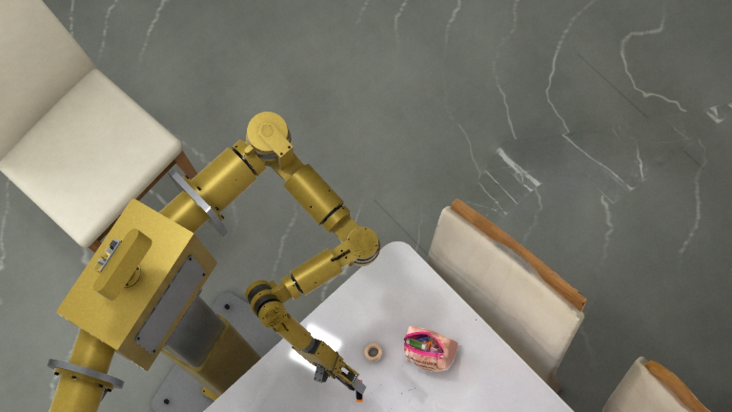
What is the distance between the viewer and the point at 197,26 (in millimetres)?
4662

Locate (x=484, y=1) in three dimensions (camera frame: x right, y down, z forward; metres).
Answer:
(0.407, -0.702, 4.572)

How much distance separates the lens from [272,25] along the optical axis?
15.197 feet

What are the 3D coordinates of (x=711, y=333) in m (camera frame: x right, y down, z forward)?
(1.073, 0.395, 4.138)

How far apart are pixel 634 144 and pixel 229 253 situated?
4.512 feet

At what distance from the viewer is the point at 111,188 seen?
398.3 cm

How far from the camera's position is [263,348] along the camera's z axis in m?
4.255

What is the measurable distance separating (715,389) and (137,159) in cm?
189.3

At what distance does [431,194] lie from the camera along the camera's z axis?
172.36 inches

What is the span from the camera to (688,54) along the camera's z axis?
174.44 inches

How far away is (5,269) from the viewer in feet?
14.629

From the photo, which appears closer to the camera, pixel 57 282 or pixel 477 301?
pixel 477 301

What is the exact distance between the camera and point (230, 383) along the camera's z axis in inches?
150.12

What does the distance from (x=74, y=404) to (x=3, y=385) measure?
1509 millimetres

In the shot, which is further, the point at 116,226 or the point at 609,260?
the point at 609,260

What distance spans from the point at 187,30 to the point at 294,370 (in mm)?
1675

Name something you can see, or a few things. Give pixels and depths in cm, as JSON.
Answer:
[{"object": "pink pouch", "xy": [426, 362], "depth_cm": 331.3}]

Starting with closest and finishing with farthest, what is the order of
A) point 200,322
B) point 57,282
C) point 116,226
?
point 116,226 → point 200,322 → point 57,282
